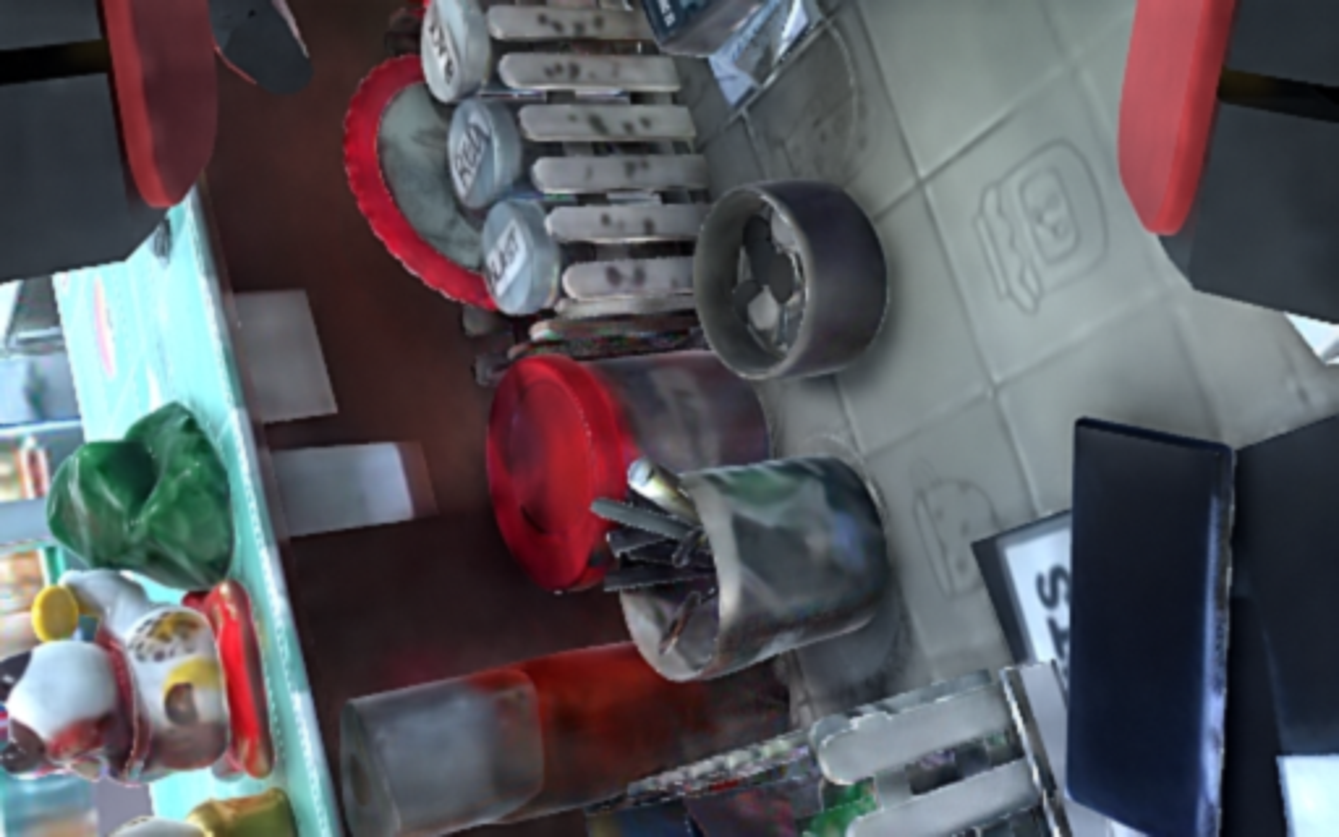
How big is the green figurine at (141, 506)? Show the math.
Real size: about 8.1 cm
Endpoints: (108, 439), (184, 590)
Apparent size = sqrt((184 - 108)^2 + (590 - 439)^2) = 169 px
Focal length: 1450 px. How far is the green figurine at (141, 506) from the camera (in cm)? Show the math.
Distance from the camera = focal length * real size / apparent size = 1450 * 8.1 / 169 = 69.5 cm
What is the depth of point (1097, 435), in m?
0.556
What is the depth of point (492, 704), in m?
0.678
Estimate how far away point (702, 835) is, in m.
0.704
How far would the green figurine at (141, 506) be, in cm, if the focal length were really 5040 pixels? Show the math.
Distance from the camera = focal length * real size / apparent size = 5040 * 8.1 / 169 = 241.6 cm
